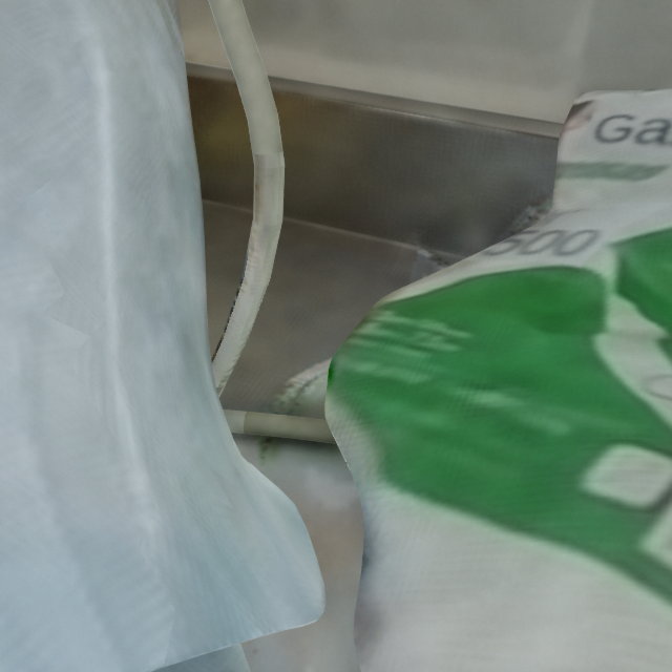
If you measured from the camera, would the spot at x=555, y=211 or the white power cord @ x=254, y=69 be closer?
the white power cord @ x=254, y=69
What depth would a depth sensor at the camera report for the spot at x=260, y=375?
26.5 centimetres
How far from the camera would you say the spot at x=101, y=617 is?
7.1 centimetres
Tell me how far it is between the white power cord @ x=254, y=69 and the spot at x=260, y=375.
11.9 centimetres
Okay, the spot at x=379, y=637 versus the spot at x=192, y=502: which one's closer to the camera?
the spot at x=192, y=502
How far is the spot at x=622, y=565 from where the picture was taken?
11.2 centimetres
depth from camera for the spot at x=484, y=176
30.3 centimetres
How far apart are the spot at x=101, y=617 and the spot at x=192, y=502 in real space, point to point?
2.9 centimetres
